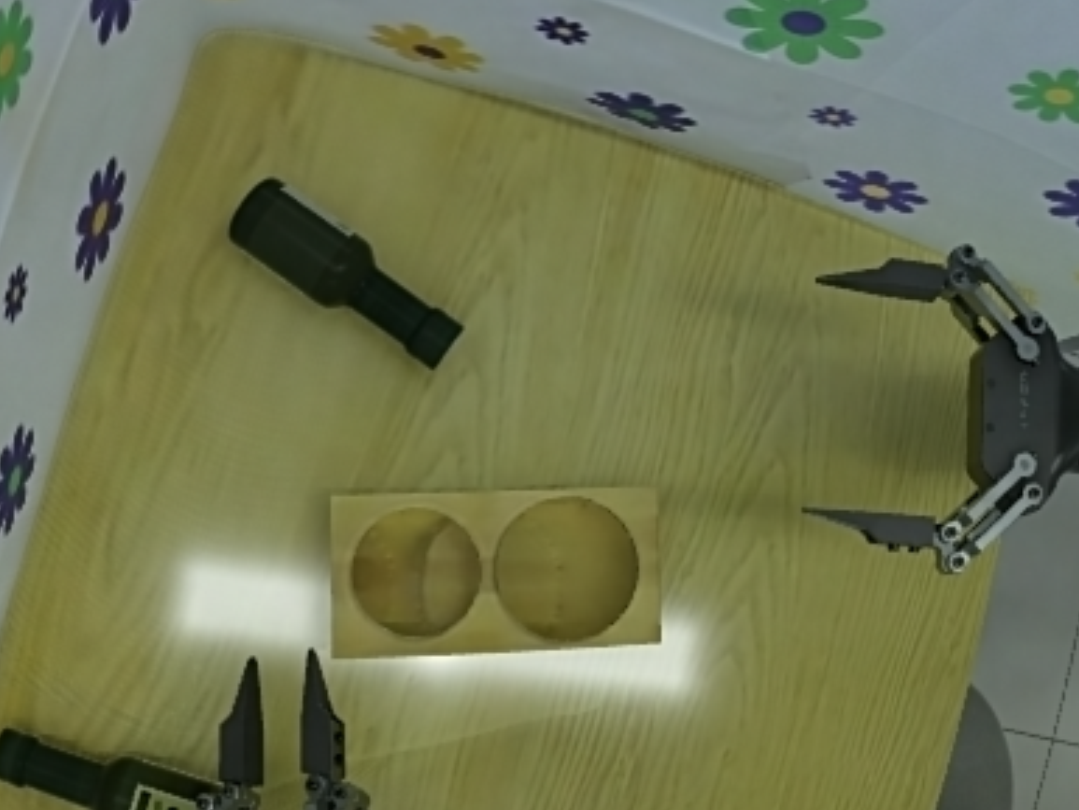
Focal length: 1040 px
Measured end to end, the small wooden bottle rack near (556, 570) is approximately 17.7 cm.
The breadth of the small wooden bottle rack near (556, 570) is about 8.7 cm.
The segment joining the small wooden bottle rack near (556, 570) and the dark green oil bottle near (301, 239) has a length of 23.9 cm.
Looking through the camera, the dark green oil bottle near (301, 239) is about 57.2 cm away.
